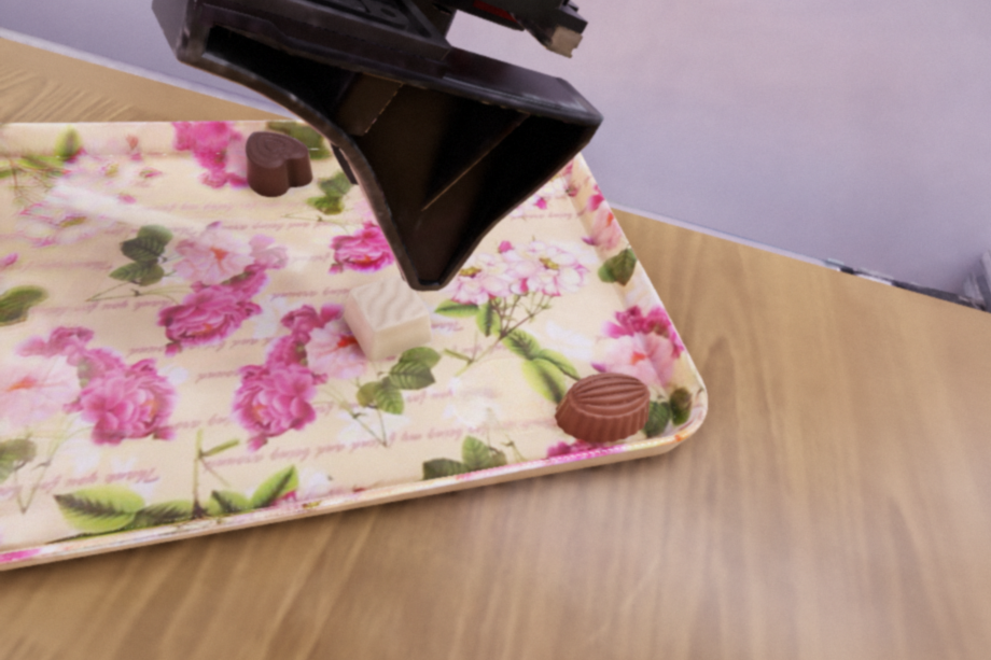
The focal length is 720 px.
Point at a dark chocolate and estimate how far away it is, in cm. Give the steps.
Position in the image: (275, 169)
Opposite edges: (279, 133), (279, 195)
Size in the image = 195 − 133 = 62 px
True size ≈ 3.1 cm
Depth = focal length × true size / size in the image = 720 × 3.1 / 62 = 36.0 cm
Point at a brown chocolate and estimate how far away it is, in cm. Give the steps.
Position in the image: (613, 417)
Opposite edges: (555, 407), (649, 407)
Size in the image = 649 − 555 = 94 px
True size ≈ 3.6 cm
Depth = focal length × true size / size in the image = 720 × 3.6 / 94 = 27.6 cm
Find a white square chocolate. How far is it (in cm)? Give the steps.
Position in the image: (375, 313)
Opposite edges: (351, 329), (423, 304)
Size in the image = √((423 − 351)² + (329 − 304)²) = 76 px
True size ≈ 3.1 cm
Depth = focal length × true size / size in the image = 720 × 3.1 / 76 = 29.4 cm
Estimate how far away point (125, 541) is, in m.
0.20
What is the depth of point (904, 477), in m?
0.29
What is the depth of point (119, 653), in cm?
19.7
